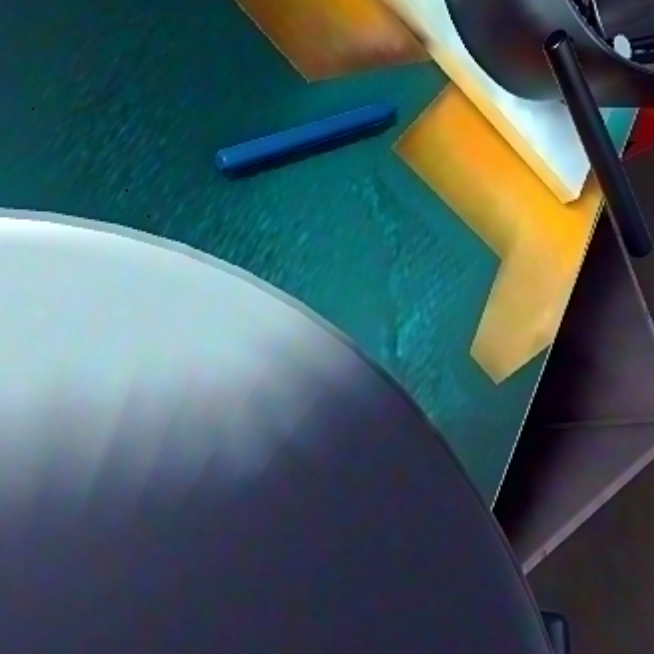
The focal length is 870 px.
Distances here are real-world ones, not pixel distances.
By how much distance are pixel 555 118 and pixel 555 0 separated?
0.093 meters

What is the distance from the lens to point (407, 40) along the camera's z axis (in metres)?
0.427

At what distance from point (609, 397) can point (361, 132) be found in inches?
21.14

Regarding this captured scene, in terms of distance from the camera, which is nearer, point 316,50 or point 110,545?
point 110,545

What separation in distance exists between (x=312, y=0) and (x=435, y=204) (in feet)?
0.359

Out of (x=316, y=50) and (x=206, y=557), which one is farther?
(x=316, y=50)

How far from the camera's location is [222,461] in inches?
2.90

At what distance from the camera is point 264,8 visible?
0.372 m

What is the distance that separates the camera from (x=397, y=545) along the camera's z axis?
77 millimetres

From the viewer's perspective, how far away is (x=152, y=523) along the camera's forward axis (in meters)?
0.073

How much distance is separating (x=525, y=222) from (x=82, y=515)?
41.5 centimetres

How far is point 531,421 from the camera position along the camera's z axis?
925 millimetres

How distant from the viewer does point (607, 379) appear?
0.846 meters

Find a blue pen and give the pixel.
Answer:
(268, 152)

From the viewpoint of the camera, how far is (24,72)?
11.67 inches

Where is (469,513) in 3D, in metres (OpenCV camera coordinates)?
(0.012, 0.016, 0.079)

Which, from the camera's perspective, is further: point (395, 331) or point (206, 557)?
point (395, 331)

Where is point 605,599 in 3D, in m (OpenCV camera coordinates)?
(0.496, 0.491, 1.661)
